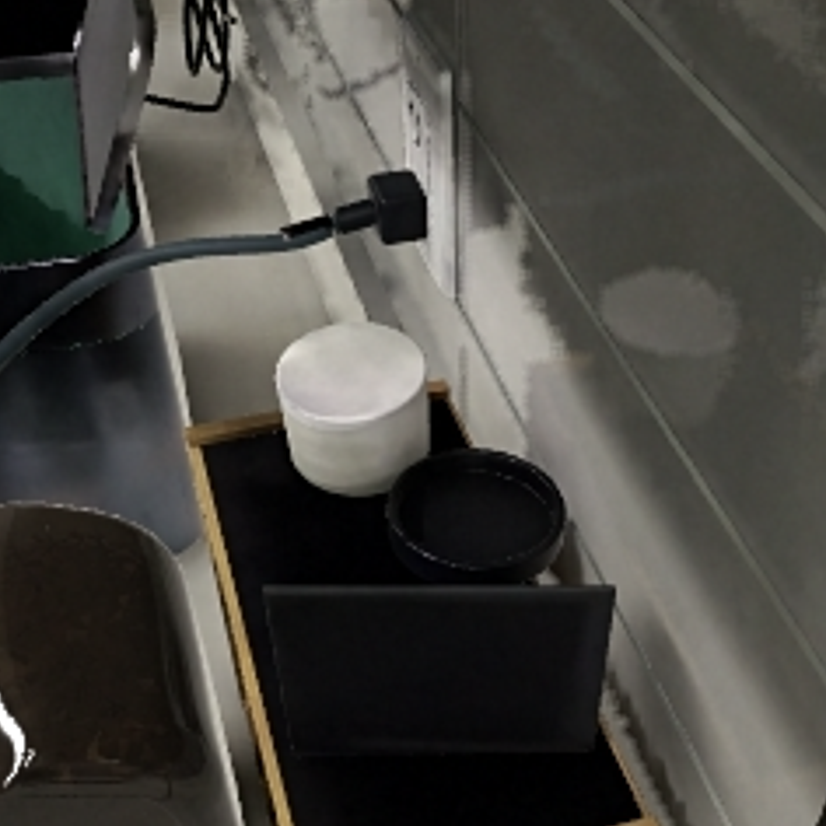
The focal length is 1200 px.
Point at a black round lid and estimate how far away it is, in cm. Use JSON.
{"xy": [516, 509], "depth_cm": 49.9}
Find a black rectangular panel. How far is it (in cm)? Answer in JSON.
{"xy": [376, 694], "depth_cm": 39.0}
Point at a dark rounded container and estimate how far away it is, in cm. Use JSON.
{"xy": [82, 785], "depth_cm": 43.2}
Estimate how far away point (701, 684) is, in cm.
38.6
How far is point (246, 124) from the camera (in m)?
1.128
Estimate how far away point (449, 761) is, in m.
0.415
